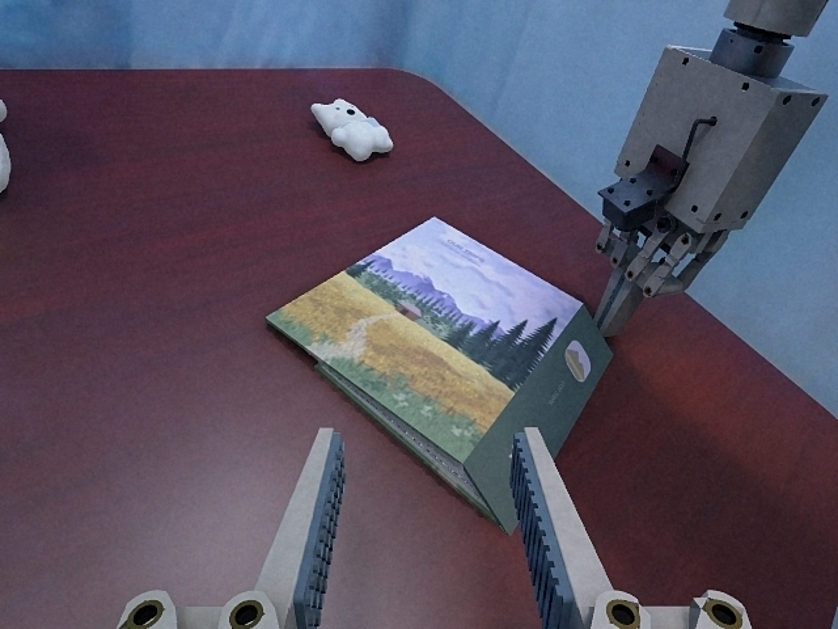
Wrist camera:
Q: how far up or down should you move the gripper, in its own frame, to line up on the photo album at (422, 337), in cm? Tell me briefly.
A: Shift 4.3 cm down.
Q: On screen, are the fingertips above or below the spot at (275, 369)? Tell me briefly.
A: The fingertips appear below the spot at (275, 369) in the photo.
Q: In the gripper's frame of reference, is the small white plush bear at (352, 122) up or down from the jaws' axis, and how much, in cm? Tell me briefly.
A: Shift 6.9 cm up.
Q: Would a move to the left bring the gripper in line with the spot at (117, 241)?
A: yes
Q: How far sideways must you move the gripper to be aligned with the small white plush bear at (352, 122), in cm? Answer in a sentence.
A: With respect to the gripper tips, the lateral displacement of the small white plush bear at (352, 122) is 6.2 cm to the left.
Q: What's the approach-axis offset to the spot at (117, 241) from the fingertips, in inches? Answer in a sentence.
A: Looking down the gripper's axis, the fingertips are behind the spot at (117, 241) by 7.0 in.
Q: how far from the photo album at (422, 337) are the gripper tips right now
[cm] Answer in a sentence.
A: The photo album at (422, 337) sits 16.7 cm from the gripper's fingertips.
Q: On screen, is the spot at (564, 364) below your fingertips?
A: No.
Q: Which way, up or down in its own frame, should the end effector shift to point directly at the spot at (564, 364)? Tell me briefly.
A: It's down in the gripper's frame.
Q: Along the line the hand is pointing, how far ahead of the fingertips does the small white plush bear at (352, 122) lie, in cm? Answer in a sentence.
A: The small white plush bear at (352, 122) lies ahead of the gripper tips, along the gripper axis, by 36.2 cm.
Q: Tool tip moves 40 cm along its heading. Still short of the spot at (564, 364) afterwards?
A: no
